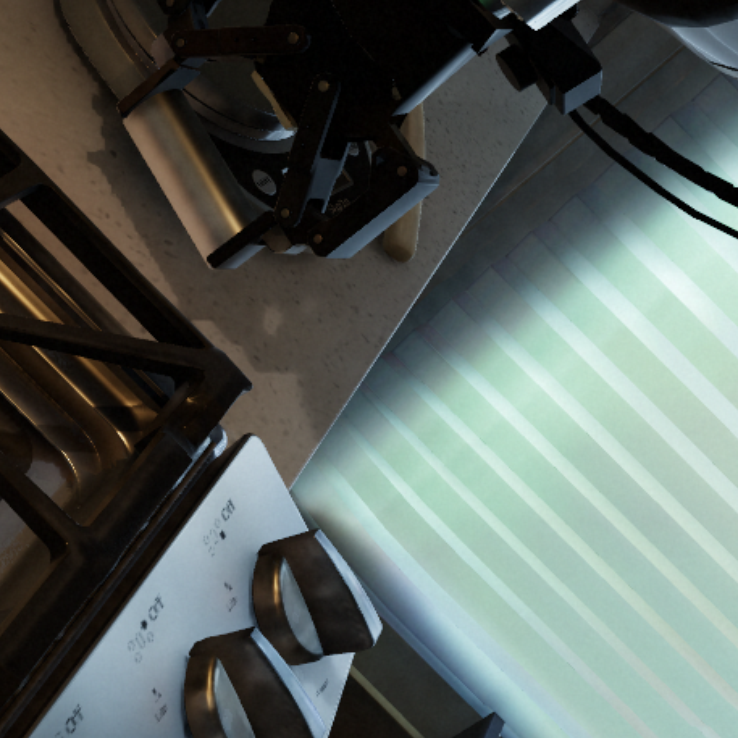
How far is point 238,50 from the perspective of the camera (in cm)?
80.4

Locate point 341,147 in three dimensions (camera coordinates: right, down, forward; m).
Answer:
(-0.012, -0.098, 0.818)

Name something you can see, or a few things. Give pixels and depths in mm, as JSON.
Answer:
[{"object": "range knob", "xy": [331, 612], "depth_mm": 752}, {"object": "small silver cylinder", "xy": [223, 209], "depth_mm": 823}]

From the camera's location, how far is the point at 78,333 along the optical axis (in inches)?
28.56

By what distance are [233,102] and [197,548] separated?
0.268 m

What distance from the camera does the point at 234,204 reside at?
2.709 feet

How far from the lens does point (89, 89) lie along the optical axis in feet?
2.961

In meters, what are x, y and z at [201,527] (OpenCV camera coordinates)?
(-0.066, 0.062, 0.733)

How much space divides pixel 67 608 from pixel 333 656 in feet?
0.587

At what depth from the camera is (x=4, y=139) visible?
761 mm

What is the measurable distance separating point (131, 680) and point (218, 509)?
98 mm

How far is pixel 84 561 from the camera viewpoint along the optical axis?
662mm

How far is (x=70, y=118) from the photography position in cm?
87.9

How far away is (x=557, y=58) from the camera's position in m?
0.825
